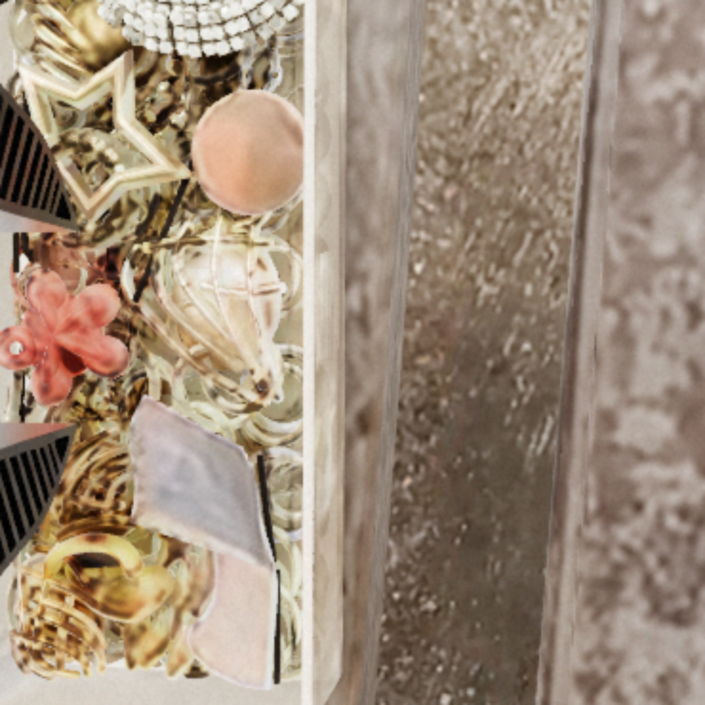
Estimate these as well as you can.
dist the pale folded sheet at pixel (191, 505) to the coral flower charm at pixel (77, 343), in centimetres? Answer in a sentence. The distance from the pale folded sheet at pixel (191, 505) to the coral flower charm at pixel (77, 343) is 3.6 centimetres.
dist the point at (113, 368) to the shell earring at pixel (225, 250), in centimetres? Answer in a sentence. The distance from the point at (113, 368) to the shell earring at pixel (225, 250) is 3.0 centimetres.
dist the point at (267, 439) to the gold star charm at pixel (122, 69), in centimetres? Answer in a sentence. The distance from the point at (267, 439) to the gold star charm at pixel (122, 69) is 7.4 centimetres.
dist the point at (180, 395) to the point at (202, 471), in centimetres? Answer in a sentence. The distance from the point at (180, 395) to the point at (202, 471) is 1.7 centimetres.
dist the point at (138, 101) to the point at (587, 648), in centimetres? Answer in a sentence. The distance from the point at (138, 101) to the point at (587, 648) is 13.8 centimetres.
